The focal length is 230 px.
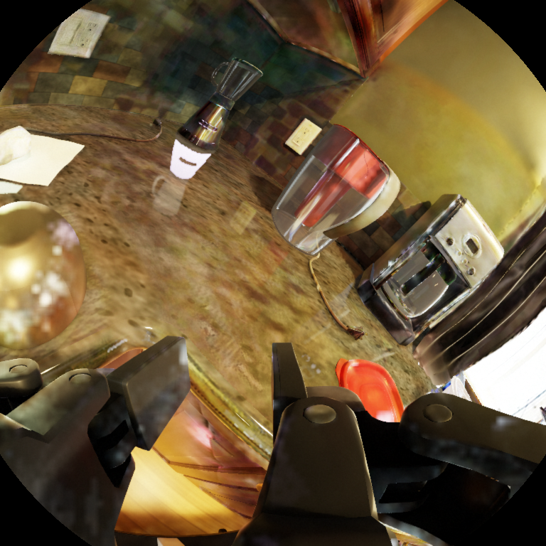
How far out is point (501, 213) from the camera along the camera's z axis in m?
0.437

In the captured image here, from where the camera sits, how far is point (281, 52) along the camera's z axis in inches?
22.88

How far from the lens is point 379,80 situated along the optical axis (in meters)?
0.493

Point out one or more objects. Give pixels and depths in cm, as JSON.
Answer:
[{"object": "blender jug", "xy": [232, 84], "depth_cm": 47.0}, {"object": "clear container", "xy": [330, 192], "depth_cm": 36.3}, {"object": "power cord", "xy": [358, 335], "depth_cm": 34.8}]

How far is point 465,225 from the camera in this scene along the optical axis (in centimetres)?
34.6

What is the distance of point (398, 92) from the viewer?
1.579 feet

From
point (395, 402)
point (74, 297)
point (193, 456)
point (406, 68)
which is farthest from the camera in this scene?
point (406, 68)

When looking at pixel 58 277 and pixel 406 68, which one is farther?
pixel 406 68

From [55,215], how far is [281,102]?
82.1 centimetres

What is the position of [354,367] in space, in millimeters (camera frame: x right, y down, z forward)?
(118, 138, 293)

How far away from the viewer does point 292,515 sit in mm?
12

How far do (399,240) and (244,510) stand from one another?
3.223 feet

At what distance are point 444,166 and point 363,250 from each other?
39.7 cm

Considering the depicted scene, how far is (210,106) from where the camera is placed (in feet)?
1.682

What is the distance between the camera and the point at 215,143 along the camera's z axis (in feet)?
1.995

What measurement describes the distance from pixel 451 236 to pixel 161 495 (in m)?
1.280

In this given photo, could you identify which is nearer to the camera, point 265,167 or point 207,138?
point 207,138

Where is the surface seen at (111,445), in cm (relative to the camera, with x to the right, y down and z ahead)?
(-3.4, 3.6, 2.8)
